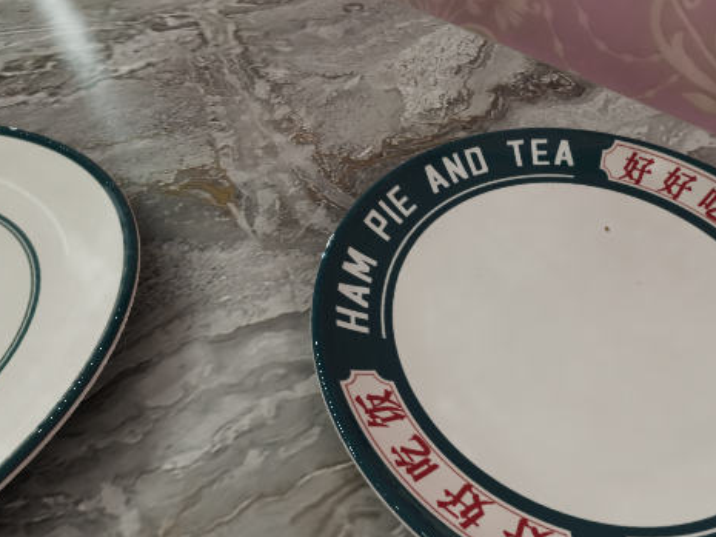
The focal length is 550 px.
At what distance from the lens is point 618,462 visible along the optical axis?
0.462ft

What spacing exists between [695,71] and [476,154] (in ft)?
0.65

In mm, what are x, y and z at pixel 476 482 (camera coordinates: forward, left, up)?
(137, -31, -55)

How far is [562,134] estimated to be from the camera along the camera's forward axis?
0.708 feet

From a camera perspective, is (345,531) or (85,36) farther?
(85,36)

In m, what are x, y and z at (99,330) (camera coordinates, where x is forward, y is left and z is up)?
(0.165, 0.070, -0.017)

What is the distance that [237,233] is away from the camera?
214 millimetres

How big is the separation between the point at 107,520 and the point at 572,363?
13.3cm

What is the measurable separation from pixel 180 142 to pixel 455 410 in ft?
0.56

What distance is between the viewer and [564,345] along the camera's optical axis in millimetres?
166

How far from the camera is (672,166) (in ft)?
0.67

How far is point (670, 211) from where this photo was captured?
0.652 ft

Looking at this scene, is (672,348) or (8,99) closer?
(672,348)

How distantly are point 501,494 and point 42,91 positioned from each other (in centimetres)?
27.2

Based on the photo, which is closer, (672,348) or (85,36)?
(672,348)

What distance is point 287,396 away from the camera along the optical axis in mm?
168

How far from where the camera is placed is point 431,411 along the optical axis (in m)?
0.15
